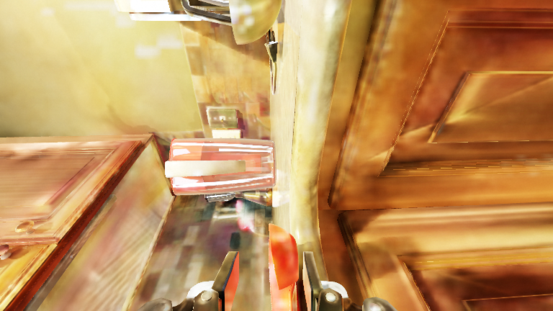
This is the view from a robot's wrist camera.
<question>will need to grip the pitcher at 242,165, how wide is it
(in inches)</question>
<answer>I'd estimate 5.1in.</answer>
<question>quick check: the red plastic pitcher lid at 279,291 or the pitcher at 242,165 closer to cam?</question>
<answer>The red plastic pitcher lid is the nearer one.</answer>
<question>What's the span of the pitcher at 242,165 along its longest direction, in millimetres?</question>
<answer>About 232mm, I think.</answer>
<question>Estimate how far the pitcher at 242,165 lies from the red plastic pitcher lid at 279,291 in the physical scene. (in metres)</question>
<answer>approx 0.309m</answer>
